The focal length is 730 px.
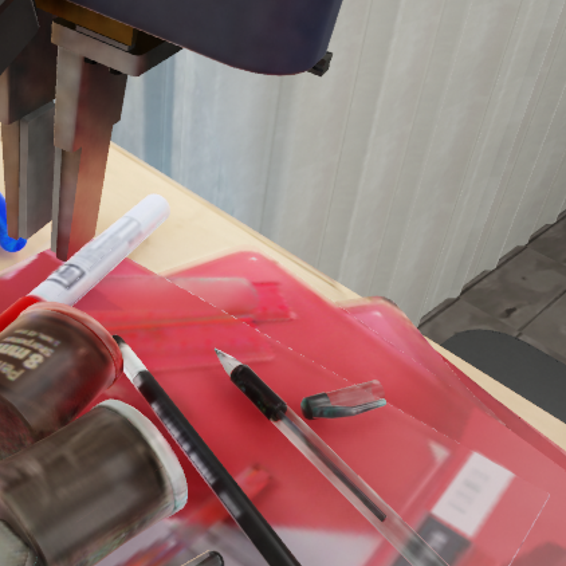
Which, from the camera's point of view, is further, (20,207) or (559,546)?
(20,207)

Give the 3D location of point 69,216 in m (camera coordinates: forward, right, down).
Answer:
(0.250, -0.073, -0.022)

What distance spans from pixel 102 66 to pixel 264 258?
5.73 inches

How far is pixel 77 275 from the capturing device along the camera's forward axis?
0.954ft

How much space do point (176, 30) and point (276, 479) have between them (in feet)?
0.46

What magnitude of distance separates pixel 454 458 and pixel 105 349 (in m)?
0.13

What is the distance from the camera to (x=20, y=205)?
256 mm

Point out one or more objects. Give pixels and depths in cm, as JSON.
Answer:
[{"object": "pen cap", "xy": [350, 396], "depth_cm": 26.0}, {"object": "red capped marker", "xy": [134, 228], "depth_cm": 32.7}]

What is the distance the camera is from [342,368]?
0.951ft

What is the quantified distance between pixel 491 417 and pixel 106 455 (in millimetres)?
152

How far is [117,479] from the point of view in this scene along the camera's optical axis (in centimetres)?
19.0

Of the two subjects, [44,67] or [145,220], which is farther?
[145,220]

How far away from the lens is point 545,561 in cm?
22.6

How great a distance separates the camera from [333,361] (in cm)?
29.2

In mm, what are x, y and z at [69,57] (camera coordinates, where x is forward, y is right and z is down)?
(210, -61, -64)

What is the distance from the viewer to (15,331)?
23.2cm

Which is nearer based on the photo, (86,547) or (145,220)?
(86,547)

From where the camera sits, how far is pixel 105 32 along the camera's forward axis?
19.9cm
